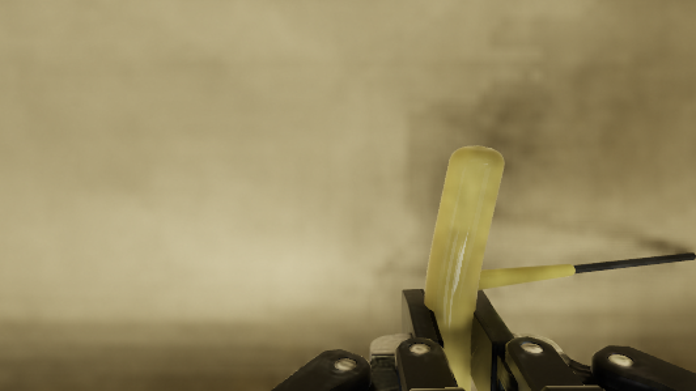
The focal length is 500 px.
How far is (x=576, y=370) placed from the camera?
0.394 ft

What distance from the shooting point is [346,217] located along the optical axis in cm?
18.1

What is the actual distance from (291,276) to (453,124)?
8.1 cm

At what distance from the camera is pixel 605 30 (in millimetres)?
168

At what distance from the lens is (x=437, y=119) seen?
174 millimetres

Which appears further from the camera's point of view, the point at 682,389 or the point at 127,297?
the point at 127,297

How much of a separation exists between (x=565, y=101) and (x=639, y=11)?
0.124 ft

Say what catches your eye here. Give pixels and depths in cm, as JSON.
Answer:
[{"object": "yellow hex key", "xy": [465, 174], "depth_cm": 13.2}]

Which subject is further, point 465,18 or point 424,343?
point 465,18

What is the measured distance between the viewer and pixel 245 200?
0.587ft

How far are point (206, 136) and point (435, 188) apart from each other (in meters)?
0.083

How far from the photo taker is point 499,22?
0.549 ft

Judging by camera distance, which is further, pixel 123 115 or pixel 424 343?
pixel 123 115

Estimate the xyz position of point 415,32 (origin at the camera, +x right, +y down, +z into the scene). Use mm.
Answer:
(23, -56, 168)

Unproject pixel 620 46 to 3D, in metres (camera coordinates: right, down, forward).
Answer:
(0.094, -0.051, 0.169)

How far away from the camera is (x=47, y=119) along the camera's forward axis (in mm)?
172

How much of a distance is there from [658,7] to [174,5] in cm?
16.3

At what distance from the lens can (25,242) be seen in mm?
181
